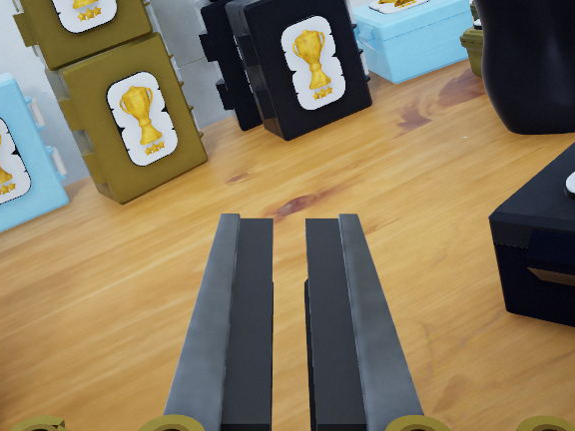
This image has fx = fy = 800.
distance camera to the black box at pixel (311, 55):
659 mm
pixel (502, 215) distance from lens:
343 mm
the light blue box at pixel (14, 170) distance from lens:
683 mm
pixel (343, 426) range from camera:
121 mm
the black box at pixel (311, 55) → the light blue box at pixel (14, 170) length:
272 mm
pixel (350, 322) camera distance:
144 mm
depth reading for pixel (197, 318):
144 mm
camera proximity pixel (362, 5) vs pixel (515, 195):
pixel (515, 195)
